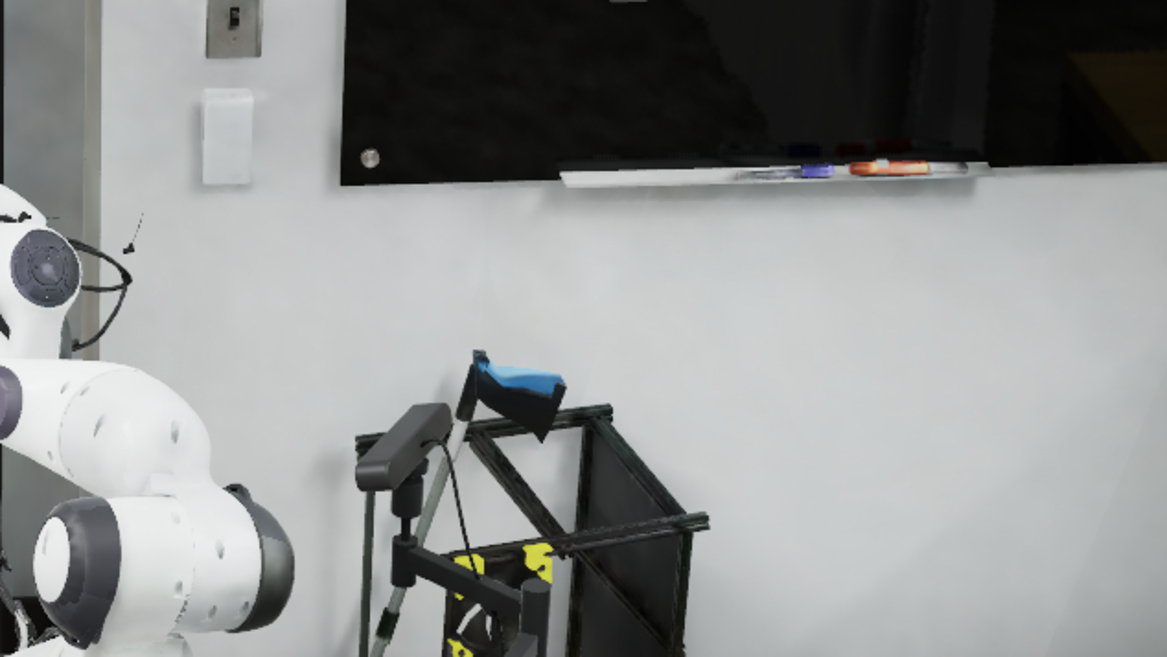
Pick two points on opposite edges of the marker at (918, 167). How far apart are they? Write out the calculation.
Real size ≈ 16.3 cm
Edges: (849, 167), (968, 167)
Apparent size = 968 - 849 = 119 px
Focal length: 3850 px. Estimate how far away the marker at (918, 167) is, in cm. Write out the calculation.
Depth = focal length · real size / apparent size = 3850 · 16.3 / 119 = 527.4 cm
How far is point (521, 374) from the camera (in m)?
5.118
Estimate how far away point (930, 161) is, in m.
5.159
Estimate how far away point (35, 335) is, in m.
3.408
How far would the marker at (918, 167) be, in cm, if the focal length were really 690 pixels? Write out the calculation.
Depth = focal length · real size / apparent size = 690 · 16.3 / 119 = 94.5 cm
